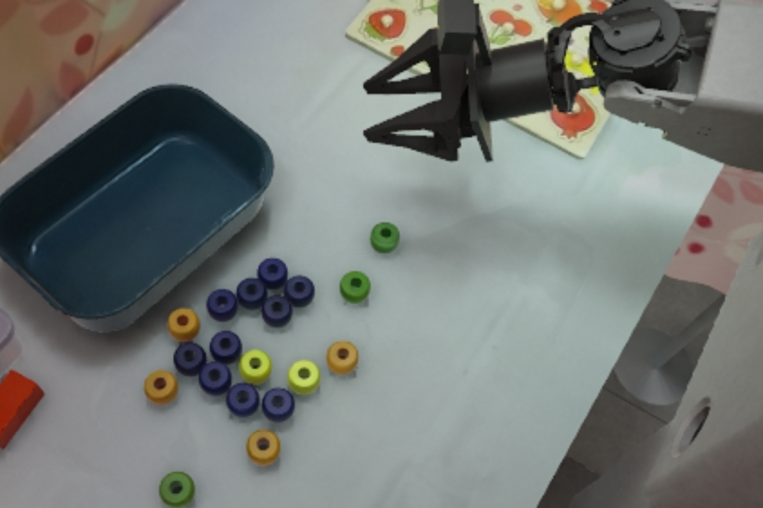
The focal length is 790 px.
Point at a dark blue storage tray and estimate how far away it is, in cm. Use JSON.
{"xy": [67, 237], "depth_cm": 73.8}
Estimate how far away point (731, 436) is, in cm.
31.0
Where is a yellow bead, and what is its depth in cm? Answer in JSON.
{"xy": [299, 371], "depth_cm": 67.9}
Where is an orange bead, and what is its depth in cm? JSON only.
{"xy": [172, 391], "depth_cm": 66.1}
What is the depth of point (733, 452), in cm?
30.8
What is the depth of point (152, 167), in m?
0.781
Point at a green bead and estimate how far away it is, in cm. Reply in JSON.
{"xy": [179, 476], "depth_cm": 62.8}
